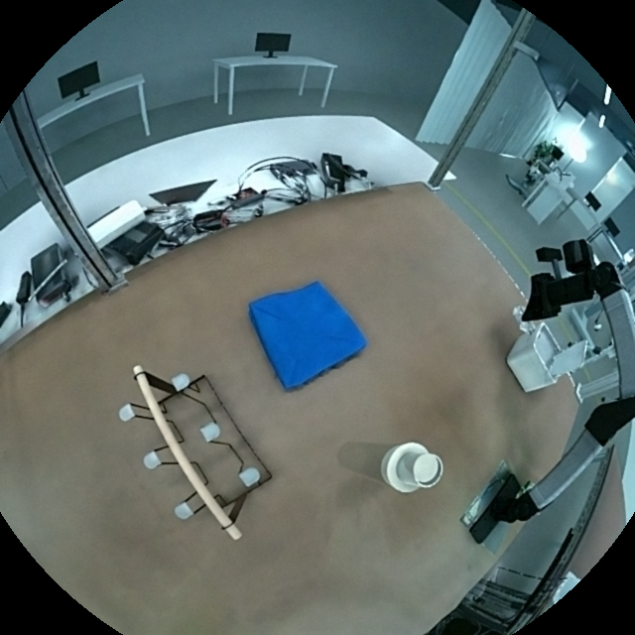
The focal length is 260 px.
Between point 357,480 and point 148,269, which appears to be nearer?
point 357,480

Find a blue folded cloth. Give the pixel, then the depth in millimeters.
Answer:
(308, 347), 495 millimeters

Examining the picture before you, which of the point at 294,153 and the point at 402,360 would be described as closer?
the point at 402,360

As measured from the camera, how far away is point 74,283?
47.9 centimetres

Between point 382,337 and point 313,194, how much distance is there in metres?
0.500

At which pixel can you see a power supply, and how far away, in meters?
(56,256), 0.449 meters

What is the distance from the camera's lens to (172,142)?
0.827m

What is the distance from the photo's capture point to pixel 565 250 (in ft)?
1.120

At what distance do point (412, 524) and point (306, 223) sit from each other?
78.6 centimetres

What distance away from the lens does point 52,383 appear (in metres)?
0.348

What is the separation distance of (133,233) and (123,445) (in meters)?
0.513

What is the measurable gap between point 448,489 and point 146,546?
643 mm

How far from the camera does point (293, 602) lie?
27.1 centimetres

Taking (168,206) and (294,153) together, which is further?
(294,153)

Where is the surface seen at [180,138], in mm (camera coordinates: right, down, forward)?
(-624, -814, 849)

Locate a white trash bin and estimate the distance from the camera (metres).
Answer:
(533,371), 0.532 metres

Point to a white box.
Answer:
(132,210)

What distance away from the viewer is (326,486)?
1.328 feet

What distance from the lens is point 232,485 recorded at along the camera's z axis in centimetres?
37.4

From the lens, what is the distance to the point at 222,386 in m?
0.453

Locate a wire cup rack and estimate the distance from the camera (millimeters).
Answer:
(158, 383), 330 millimeters

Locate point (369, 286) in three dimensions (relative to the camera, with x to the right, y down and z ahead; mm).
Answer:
(129, -78, 625)
